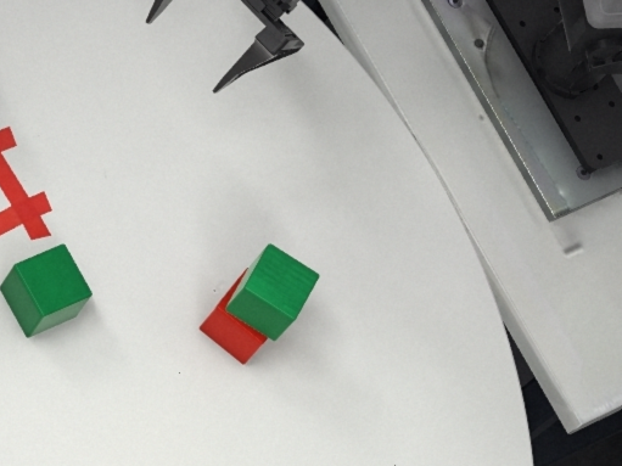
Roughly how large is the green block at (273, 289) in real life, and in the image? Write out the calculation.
Physical span ≈ 6.8 cm
Edge pixels: (250, 327), (294, 258)
Span in pixels = √((294 - 250)² + (327 - 258)²) = 82 px
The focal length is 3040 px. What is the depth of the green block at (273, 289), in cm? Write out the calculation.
Distance = focal length · physical span / span in pixels = 3040 · 6.8 / 82 = 252.1 cm
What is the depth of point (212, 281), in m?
2.559
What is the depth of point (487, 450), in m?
2.591
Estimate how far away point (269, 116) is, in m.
2.635
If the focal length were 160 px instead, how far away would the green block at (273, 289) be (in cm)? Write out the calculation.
Distance = focal length · physical span / span in pixels = 160 · 6.8 / 82 = 13.3 cm
